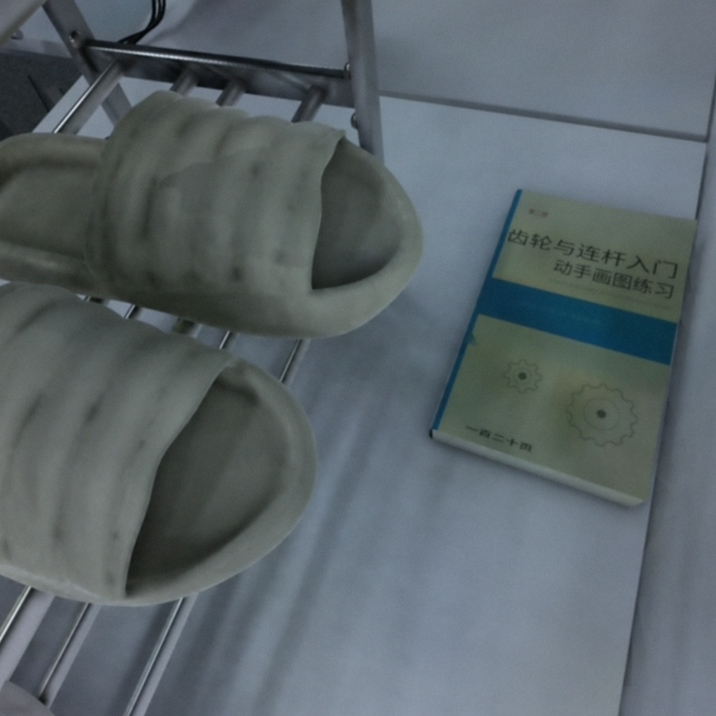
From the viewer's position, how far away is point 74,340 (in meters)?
0.185

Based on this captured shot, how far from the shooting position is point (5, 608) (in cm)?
42.0

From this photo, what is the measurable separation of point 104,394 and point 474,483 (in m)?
0.311

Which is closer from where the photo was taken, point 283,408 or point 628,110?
point 283,408

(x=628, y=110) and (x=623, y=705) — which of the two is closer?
(x=623, y=705)

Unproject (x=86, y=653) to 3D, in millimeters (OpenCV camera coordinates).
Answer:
(-206, 224, 397)

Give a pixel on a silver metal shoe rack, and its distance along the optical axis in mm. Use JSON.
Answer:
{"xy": [358, 76], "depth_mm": 304}

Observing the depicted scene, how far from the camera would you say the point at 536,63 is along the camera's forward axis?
2.091ft

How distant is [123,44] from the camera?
36.1 centimetres

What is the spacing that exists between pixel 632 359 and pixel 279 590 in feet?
1.092

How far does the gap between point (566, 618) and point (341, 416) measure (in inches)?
8.96

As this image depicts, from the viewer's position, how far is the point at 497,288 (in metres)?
0.464

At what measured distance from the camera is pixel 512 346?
0.438m

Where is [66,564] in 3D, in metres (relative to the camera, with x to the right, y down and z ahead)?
(-0.096, 0.068, 0.172)

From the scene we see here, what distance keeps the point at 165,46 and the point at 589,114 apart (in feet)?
1.934

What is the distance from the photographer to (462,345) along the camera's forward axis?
44.4cm

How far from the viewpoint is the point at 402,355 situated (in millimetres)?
476
